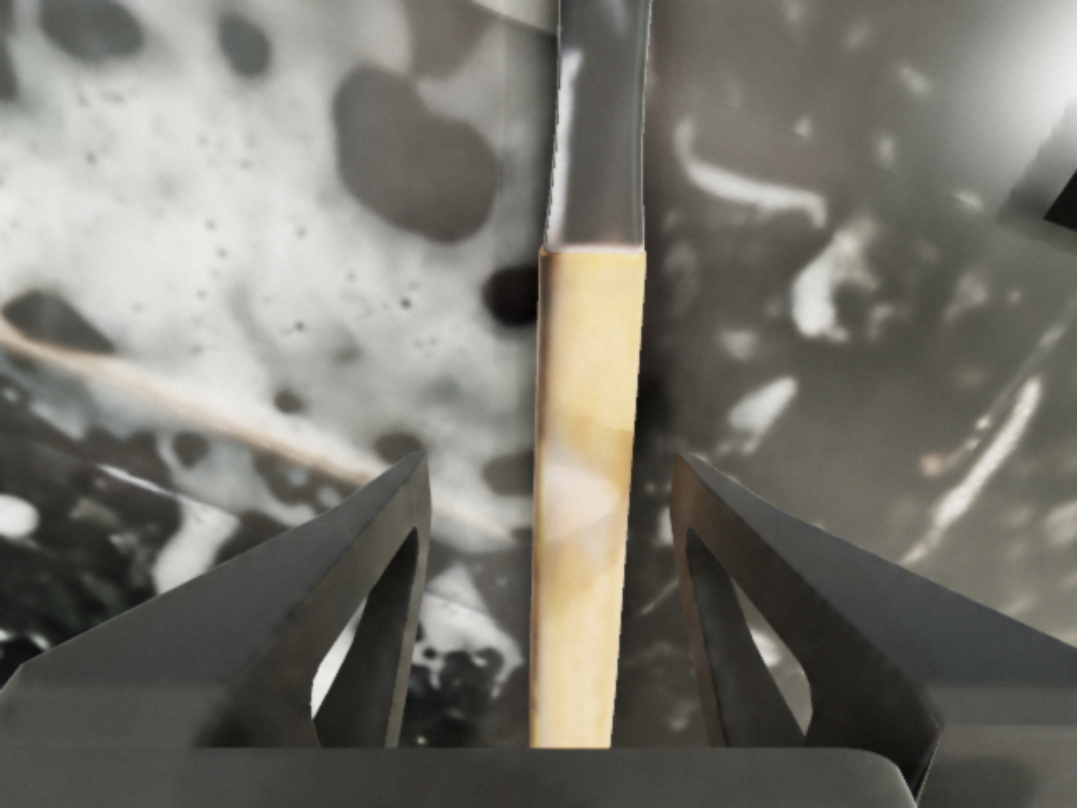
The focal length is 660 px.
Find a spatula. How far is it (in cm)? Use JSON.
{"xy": [584, 608], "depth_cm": 14.0}
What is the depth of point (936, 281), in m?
0.120
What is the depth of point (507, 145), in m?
0.111
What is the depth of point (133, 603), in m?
0.159
